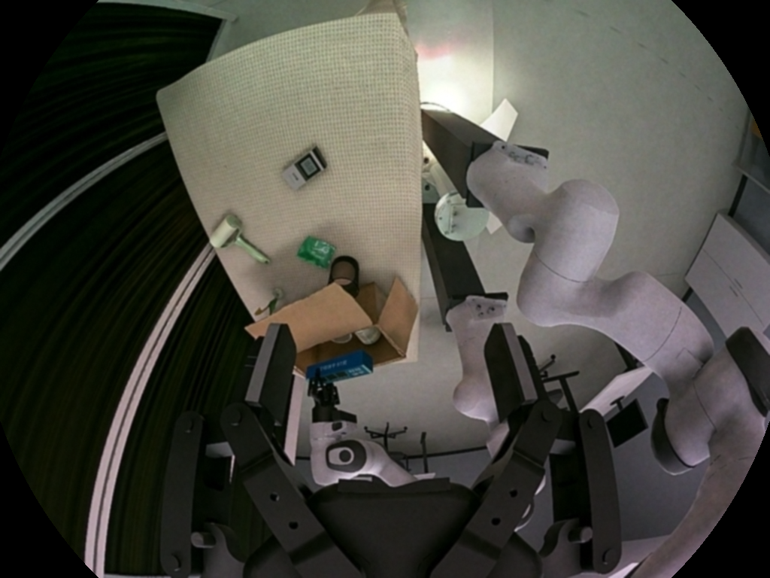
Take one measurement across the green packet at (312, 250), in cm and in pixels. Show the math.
Physical span ~ 9.2 cm
Opposite edges: (301, 245), (330, 258)
Span in pixels = sqrt((330 - 301)**2 + (258 - 245)**2) = 32 px
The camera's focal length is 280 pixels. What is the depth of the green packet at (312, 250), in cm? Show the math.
Depth = focal length * physical span / span in pixels = 280 * 9.2 / 32 = 80.5 cm
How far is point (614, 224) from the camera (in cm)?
27.5
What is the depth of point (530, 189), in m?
0.429
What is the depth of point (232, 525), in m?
0.752
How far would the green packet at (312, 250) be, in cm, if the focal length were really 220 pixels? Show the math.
Depth = focal length * physical span / span in pixels = 220 * 9.2 / 32 = 63.2 cm
